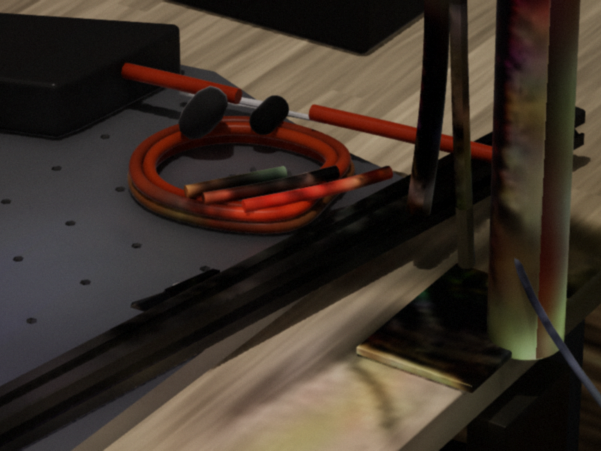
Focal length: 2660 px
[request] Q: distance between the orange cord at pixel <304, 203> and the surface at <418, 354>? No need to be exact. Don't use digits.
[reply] twelve centimetres
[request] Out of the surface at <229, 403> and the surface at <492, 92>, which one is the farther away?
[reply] the surface at <492, 92>
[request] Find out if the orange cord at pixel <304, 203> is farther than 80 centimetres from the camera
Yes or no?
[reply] yes
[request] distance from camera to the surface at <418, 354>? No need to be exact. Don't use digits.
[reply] one hundred eighteen centimetres
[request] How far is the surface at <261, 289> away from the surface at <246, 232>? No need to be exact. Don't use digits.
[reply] eight centimetres
